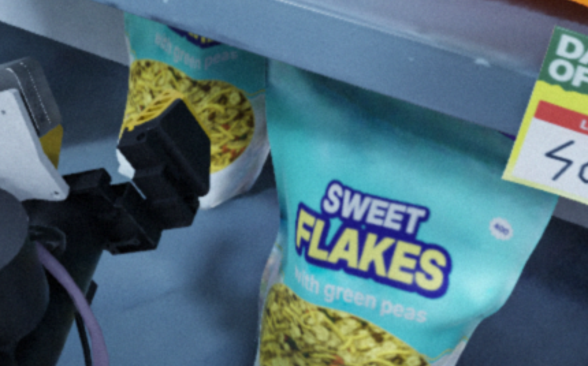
<question>distance from camera to point (562, 127)?</question>
<answer>37 cm.</answer>
<question>If you measured straight from point (430, 318) to point (253, 172) with a ruler, what would you get?</question>
<answer>32 cm.</answer>
<question>Point (253, 172) and point (341, 120): which is further from the camera?</question>
<answer>Point (253, 172).</answer>
